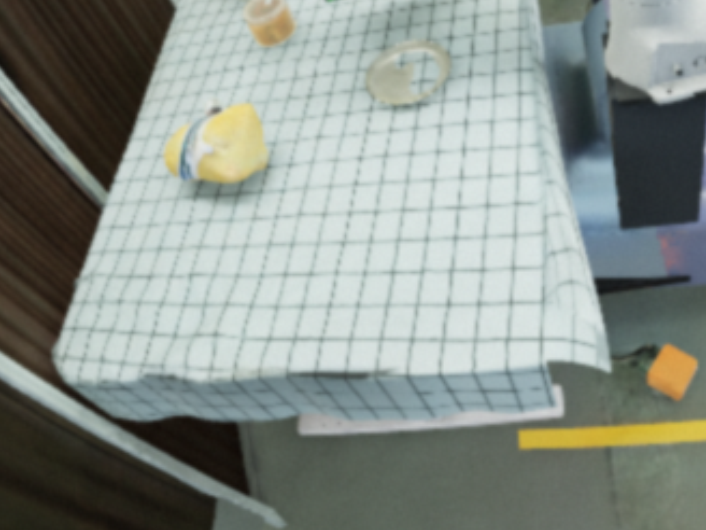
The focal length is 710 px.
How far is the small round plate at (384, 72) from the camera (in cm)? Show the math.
True size ≈ 13.7 cm
Edges: (366, 86), (450, 58)
Size in pixels = sqrt((450 - 366)^2 + (86 - 58)^2) = 89 px
Distance from the camera = focal length * true size / size in pixels = 710 * 13.7 / 89 = 109.3 cm
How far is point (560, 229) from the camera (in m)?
0.867
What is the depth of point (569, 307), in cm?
80.0
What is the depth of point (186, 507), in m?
1.098
